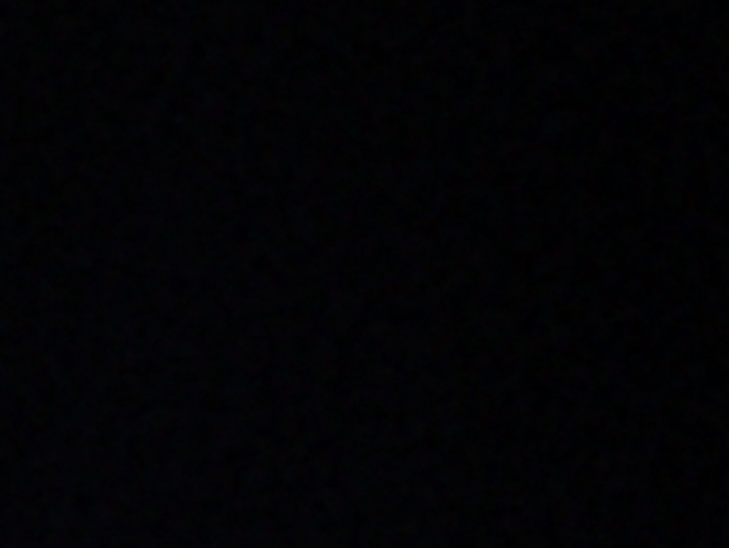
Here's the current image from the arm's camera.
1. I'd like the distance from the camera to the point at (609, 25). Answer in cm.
Around 2.8 centimetres.
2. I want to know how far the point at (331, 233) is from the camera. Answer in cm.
Around 2.8 centimetres.
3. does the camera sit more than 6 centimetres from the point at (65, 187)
No
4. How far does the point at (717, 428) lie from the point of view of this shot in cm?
That's 3.0 centimetres.
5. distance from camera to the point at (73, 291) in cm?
The point at (73, 291) sits about 2.7 centimetres away.
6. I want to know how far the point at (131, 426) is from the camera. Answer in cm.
It's about 2.8 centimetres away.
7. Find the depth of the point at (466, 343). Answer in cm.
Close to 2.8 centimetres.
